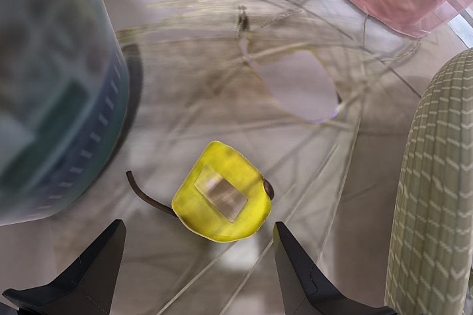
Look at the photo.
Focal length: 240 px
Centering the tool tip on the point at [239, 193] calls for a sideways translation of 0.025 m to the right.
Centering the tool tip on the point at [108, 35] calls for a sideways translation of 0.063 m to the left.
Centering the tool tip on the point at [61, 115] calls for a sideways translation of 0.068 m to the left.
